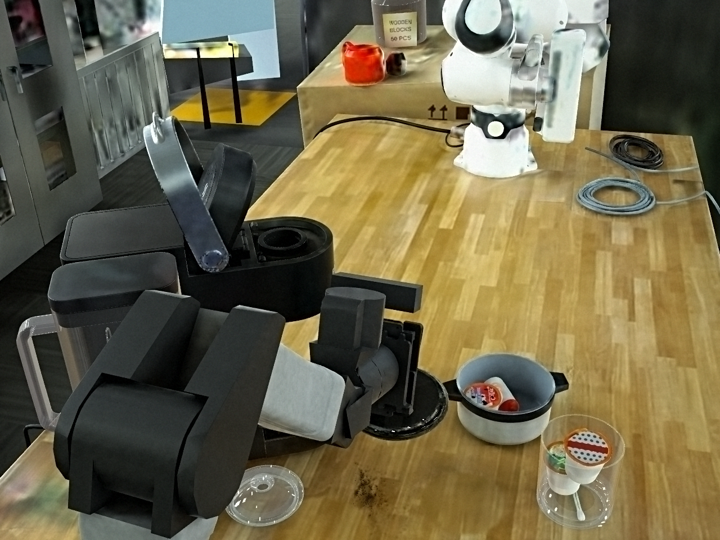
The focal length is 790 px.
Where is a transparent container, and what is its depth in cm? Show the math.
Position in the image: (595, 499)
Endpoints: (575, 528), (585, 415)
Apparent span = √((585 - 575)² + (528 - 415)²) = 113 px
Actual span ≈ 12.5 cm
Distance = focal length × actual span / apparent span = 790 × 12.5 / 113 = 87.4 cm
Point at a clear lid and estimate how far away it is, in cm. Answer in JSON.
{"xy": [257, 501], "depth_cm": 90.5}
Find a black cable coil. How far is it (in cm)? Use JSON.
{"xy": [636, 140], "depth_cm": 184.8}
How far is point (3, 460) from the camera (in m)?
2.07
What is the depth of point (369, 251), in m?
1.46
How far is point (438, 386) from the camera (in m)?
0.94
